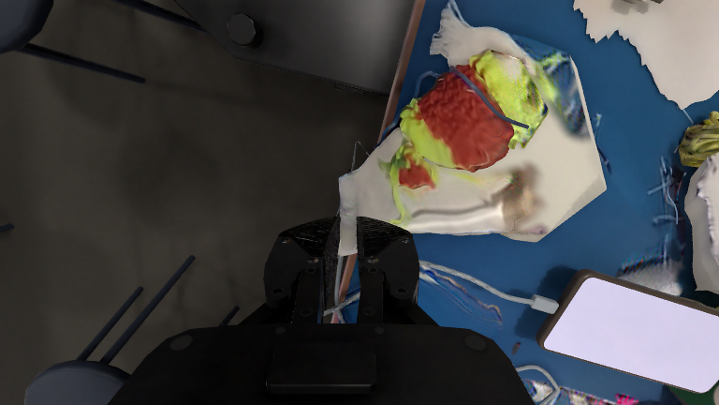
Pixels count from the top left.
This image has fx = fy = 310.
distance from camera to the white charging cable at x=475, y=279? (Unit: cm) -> 23 cm
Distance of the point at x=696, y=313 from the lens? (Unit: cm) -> 23 cm
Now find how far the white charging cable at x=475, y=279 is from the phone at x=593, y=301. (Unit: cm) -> 9 cm
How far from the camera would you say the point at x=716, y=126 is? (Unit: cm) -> 21 cm
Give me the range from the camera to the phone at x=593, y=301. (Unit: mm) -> 232 mm
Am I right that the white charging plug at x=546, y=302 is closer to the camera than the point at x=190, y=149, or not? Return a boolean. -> true
